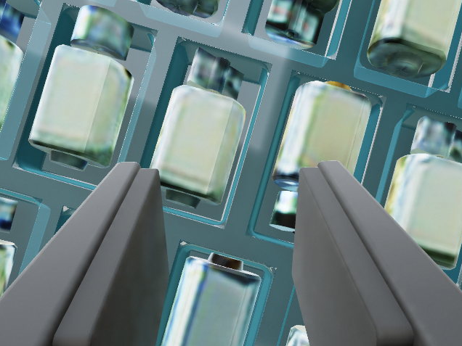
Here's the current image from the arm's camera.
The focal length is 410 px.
In end-effector coordinates, the vertical delta from the gripper's pointing axis to the motor at (199, 135) is 0.3 inches up.
For the fingers to line up with the motor at (199, 135), the hand should shift 0.3 inches left.
In the wrist camera view, aligning the jaws with the silvery blue-grey block at (187, 343) takes a move of 0.4 inches left and 1.4 inches down.
Measured sideways from the fingers, the position of the point at (172, 180) is 0.5 inches left.
